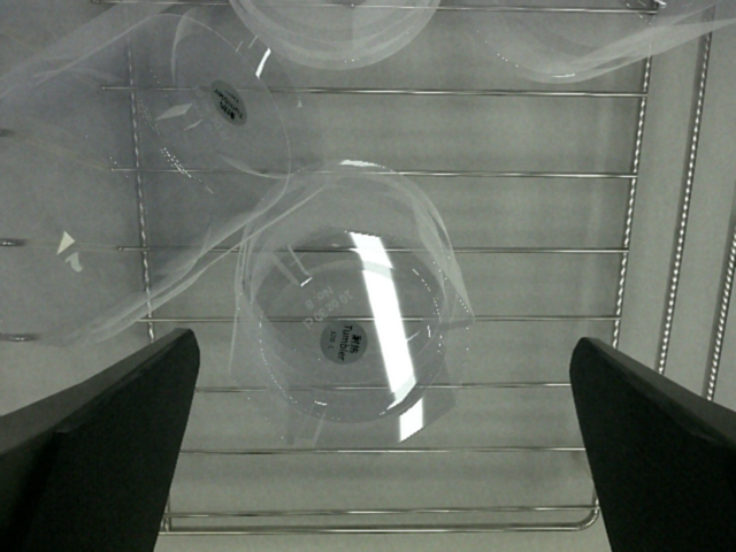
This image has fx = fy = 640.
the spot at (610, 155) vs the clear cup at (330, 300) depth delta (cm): 10.4
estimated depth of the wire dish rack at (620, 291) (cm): 26.3
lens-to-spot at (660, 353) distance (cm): 24.0
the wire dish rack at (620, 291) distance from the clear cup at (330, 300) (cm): 14.8
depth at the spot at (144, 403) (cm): 11.6
